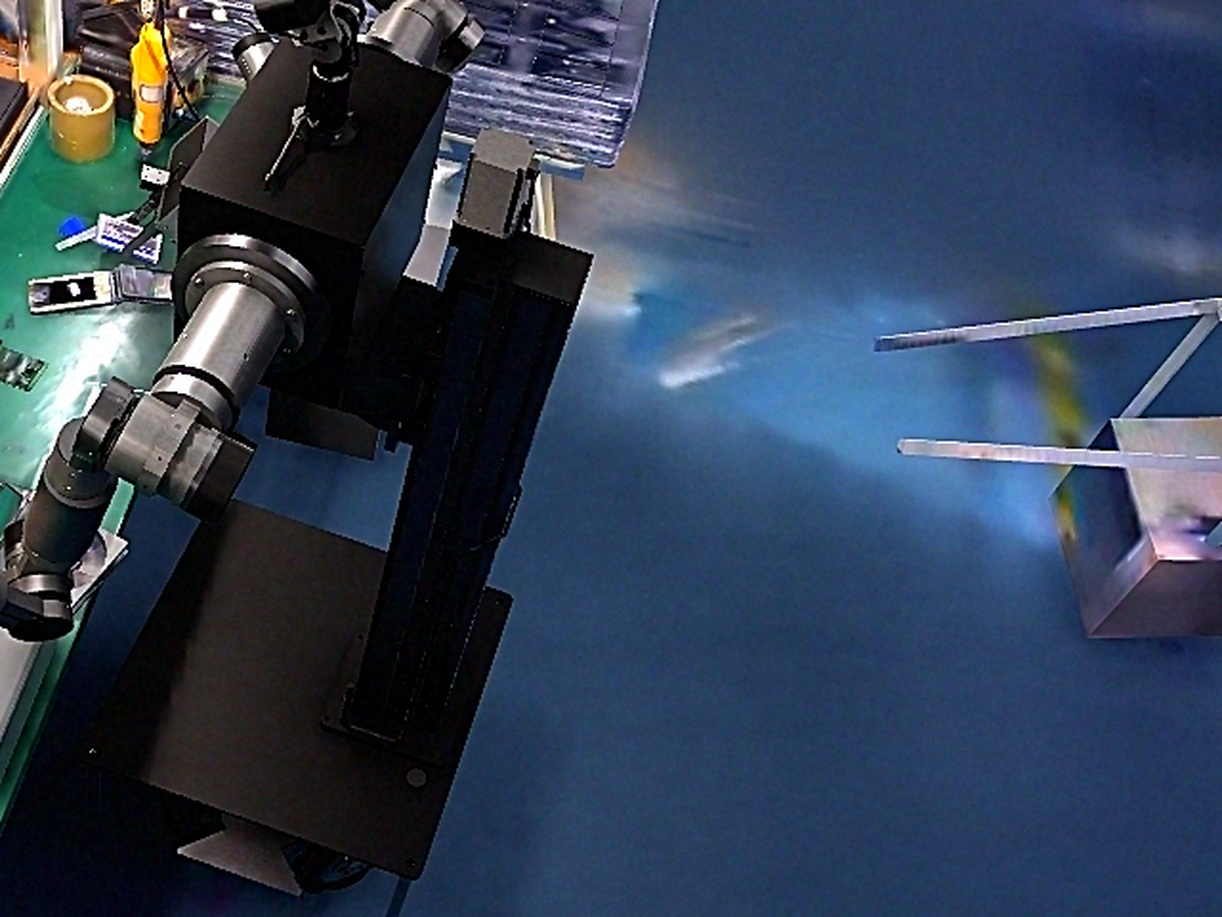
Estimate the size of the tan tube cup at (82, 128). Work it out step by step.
True size ≈ 12.3 cm
Edge pixels: (82, 74), (82, 159)
Size in the image = 159 − 74 = 85 px
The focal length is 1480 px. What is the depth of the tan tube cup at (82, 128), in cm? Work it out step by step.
Distance = focal length × true size ÷ size in the image = 1480 × 12.3 ÷ 85 = 214.2 cm
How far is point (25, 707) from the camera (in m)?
1.567
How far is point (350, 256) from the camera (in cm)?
135.6
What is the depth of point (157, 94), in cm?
204.2
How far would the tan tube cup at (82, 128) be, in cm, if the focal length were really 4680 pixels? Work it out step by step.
Distance = focal length × true size ÷ size in the image = 4680 × 12.3 ÷ 85 = 677.2 cm
